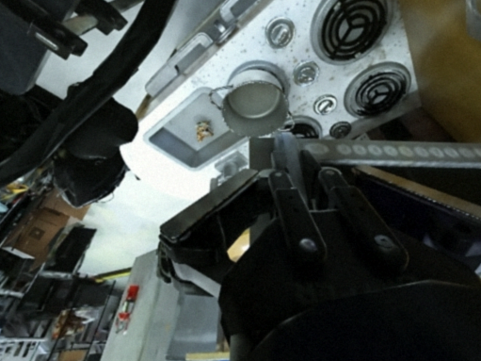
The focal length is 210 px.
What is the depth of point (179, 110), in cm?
48.8
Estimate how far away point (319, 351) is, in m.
0.033
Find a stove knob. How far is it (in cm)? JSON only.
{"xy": [280, 28], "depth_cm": 36.1}
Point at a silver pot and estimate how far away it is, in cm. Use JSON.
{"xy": [263, 100], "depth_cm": 45.3}
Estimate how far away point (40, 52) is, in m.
0.261
